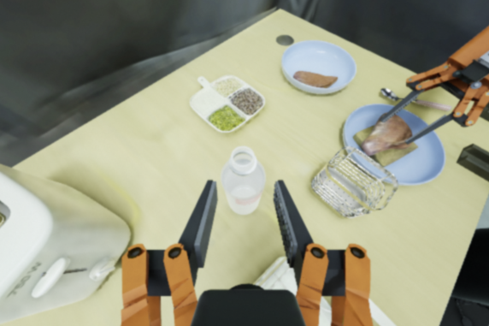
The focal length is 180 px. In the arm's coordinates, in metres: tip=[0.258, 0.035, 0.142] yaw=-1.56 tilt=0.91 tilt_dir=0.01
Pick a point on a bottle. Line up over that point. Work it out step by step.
Bottle: at (246, 171)
Where the gripper would land: (244, 221)
Error right in the picture ≈ 0.001 m
Error up in the picture ≈ 0.031 m
Picture right, in the arm's axes = (cos(yaw), sin(yaw)) = (cos(-1.56), sin(-1.56)) = (0.011, -1.000)
Picture up, in the arm's axes = (-sin(yaw), cos(yaw)) = (1.000, 0.011)
Move = error right × picture right + error up × picture up = 0.001 × (0.011, -1.000) + 0.031 × (1.000, 0.011) = (0.031, -0.001) m
Goal = tip + move = (0.258, 0.035) + (0.031, -0.001) = (0.289, 0.034) m
Length of the move = √(0.031² + (-0.001)²) = 0.031 m
Lined up before moving (within 0.02 m)? 0.031 ≥ 0.02, so no
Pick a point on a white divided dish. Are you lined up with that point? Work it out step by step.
White divided dish: at (247, 117)
Where the gripper would land: (244, 221)
Error right in the picture ≈ 0.006 m
Error up in the picture ≈ 0.244 m
Picture right, in the arm's axes = (cos(yaw), sin(yaw)) = (cos(-1.56), sin(-1.56)) = (0.011, -1.000)
Picture up, in the arm's axes = (-sin(yaw), cos(yaw)) = (1.000, 0.011)
Move = error right × picture right + error up × picture up = 0.006 × (0.011, -1.000) + 0.244 × (1.000, 0.011) = (0.244, -0.003) m
Goal = tip + move = (0.258, 0.035) + (0.244, -0.003) = (0.502, 0.032) m
Length of the move = √(0.244² + (-0.003)²) = 0.244 m
Lined up (within 0.02 m)? 0.244 ≥ 0.02, so no
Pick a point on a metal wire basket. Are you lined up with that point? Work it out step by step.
Metal wire basket: at (335, 188)
Where the gripper would land: (244, 221)
Error right in the picture ≈ 0.188 m
Error up in the picture ≈ 0.065 m
Picture right, in the arm's axes = (cos(yaw), sin(yaw)) = (cos(-1.56), sin(-1.56)) = (0.011, -1.000)
Picture up, in the arm's axes = (-sin(yaw), cos(yaw)) = (1.000, 0.011)
Move = error right × picture right + error up × picture up = 0.188 × (0.011, -1.000) + 0.065 × (1.000, 0.011) = (0.067, -0.187) m
Goal = tip + move = (0.258, 0.035) + (0.067, -0.187) = (0.325, -0.152) m
Length of the move = √(0.067² + (-0.187)²) = 0.199 m
Lined up (within 0.02 m)? 0.199 ≥ 0.02, so no
